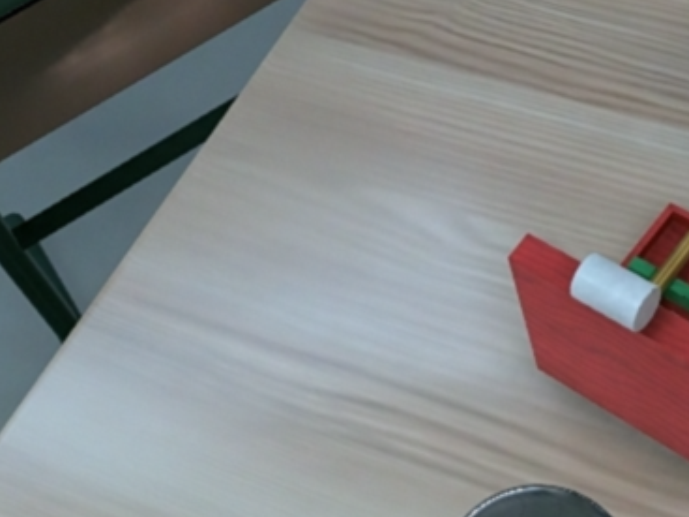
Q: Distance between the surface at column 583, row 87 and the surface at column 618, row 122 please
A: ~2.8 centimeters
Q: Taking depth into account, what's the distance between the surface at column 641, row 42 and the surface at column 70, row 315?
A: ~90.3 centimeters
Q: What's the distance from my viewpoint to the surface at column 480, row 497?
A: ~48.7 centimeters
